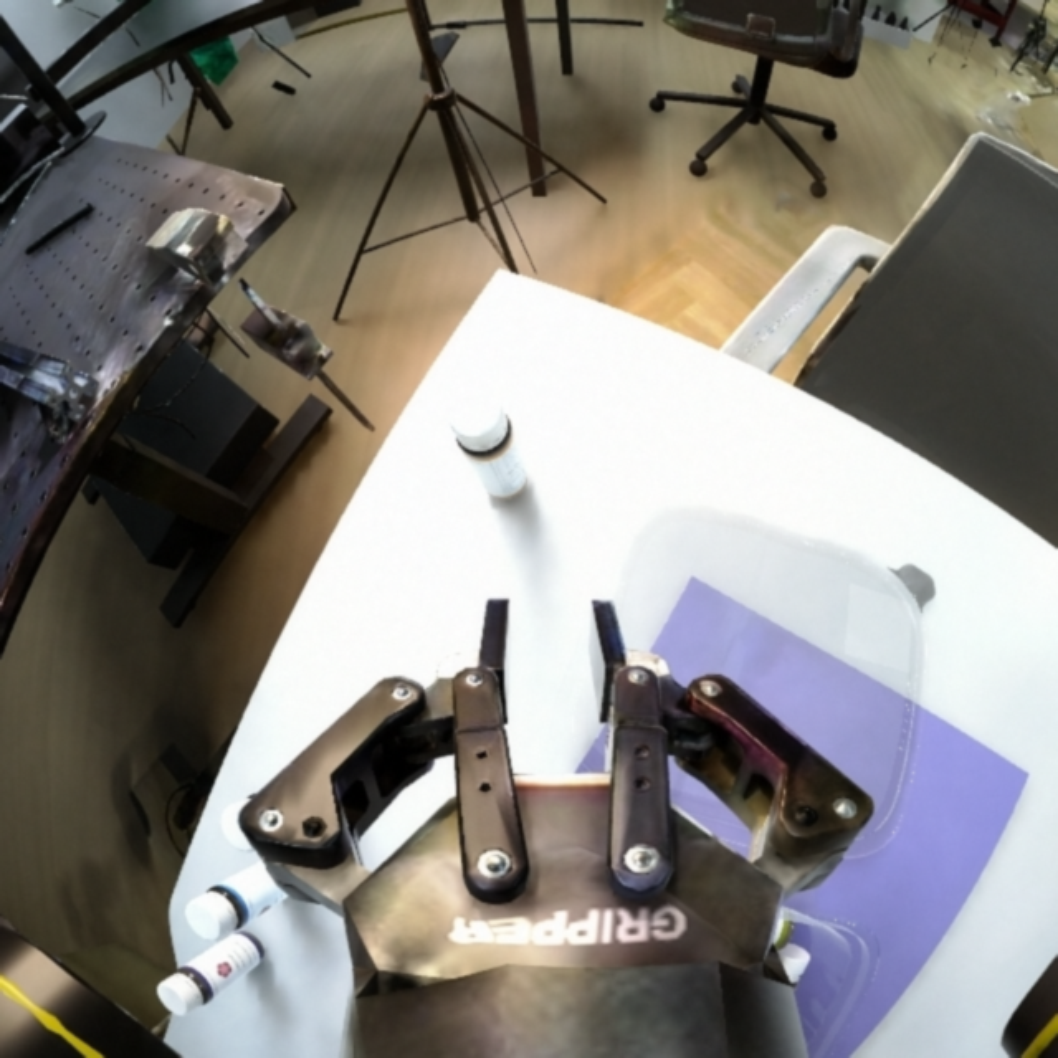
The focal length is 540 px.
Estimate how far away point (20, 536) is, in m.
0.250
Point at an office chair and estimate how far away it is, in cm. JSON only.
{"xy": [807, 28], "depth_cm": 67.3}
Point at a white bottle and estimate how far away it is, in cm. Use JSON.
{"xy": [508, 462], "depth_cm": 22.8}
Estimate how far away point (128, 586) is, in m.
1.117
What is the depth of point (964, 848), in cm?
19.4
